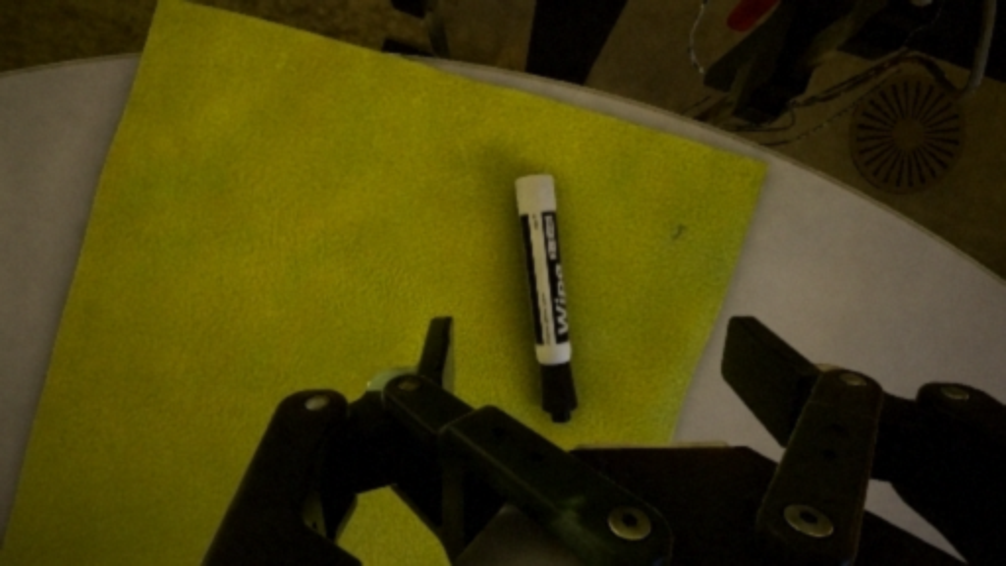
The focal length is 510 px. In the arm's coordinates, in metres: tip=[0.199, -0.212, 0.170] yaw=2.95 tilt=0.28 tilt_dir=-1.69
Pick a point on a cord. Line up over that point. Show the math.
Cord: pixel (985, 18)
Where the gripper would land: (557, 301)
Error right in the picture ≈ 0.183 m
Error up in the picture ≈ 0.124 m
Picture right, in the arm's axes = (cos(yaw), sin(yaw)) = (cos(2.95), sin(2.95)) = (-0.982, 0.190)
Picture up, in the arm's axes = (-sin(yaw), cos(yaw)) = (-0.190, -0.982)
Move = error right × picture right + error up × picture up = 0.183 × (-0.982, 0.190) + 0.124 × (-0.190, -0.982) = (-0.203, -0.087) m
Target = tip + move = (0.199, -0.212) + (-0.203, -0.087) = (-0.004, -0.299) m
Distance to move = √((-0.203)² + (-0.087)²) = 0.221 m
Lined up to begin with (within 0.02 m)? 0.221 ≥ 0.02, so no
